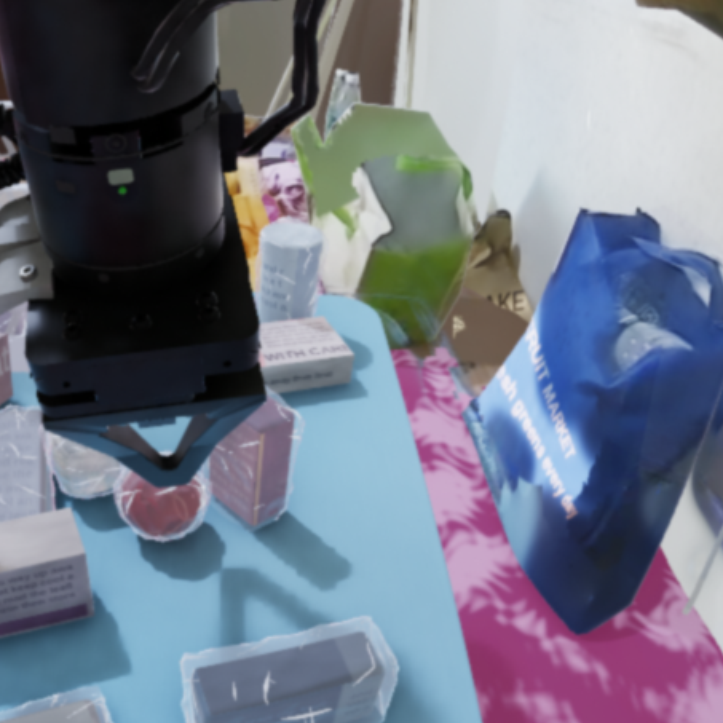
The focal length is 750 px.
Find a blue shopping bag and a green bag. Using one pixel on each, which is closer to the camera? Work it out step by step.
Blue shopping bag: pixel (624, 326), depth ~ 62.4 cm
Green bag: pixel (415, 217), depth ~ 89.1 cm
Compare the depths: 62.4 < 89.1
Closer to the camera: blue shopping bag
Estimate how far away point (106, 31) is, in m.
0.15
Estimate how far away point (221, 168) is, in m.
0.21
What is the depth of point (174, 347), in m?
0.20
